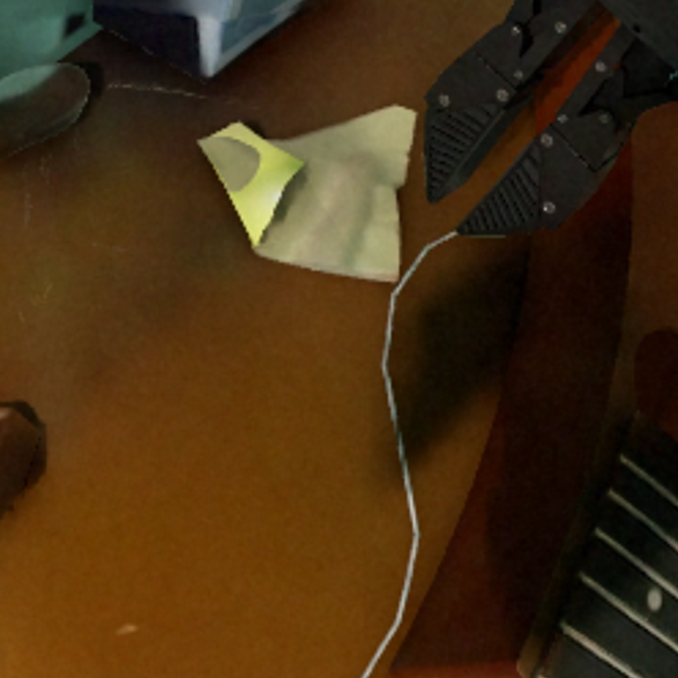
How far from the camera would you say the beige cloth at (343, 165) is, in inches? approximately 13.4 inches
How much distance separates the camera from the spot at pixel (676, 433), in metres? approximately 0.310 metres
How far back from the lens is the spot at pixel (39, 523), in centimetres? approximately 22.6 centimetres
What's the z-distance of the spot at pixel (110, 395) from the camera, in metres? approximately 0.256 metres
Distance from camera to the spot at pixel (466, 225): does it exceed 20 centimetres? yes
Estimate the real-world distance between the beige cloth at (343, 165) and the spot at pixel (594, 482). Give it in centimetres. approximately 20.1 centimetres
